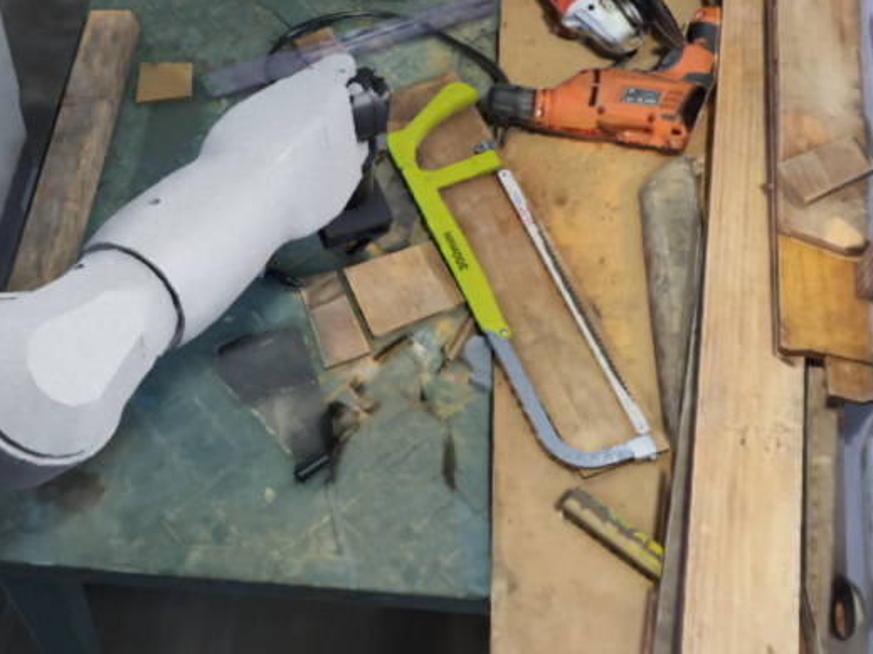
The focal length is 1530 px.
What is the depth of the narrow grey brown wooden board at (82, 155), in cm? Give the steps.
Real size ~ 5.4 cm
Edges: (50, 146), (104, 162)
Size in pixels = sqrt((104 - 50)**2 + (162 - 146)**2) = 56 px
Distance = focal length * real size / size in pixels = 1530 * 5.4 / 56 = 147.5 cm
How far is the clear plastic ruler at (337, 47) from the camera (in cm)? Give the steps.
Real size ~ 33.3 cm
Edges: (205, 87), (492, 1)
Size in pixels = sqrt((492 - 205)**2 + (87 - 1)**2) = 300 px
Distance = focal length * real size / size in pixels = 1530 * 33.3 / 300 = 169.8 cm
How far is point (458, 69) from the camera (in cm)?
166.4
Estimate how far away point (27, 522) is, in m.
1.347
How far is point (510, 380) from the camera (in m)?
1.455
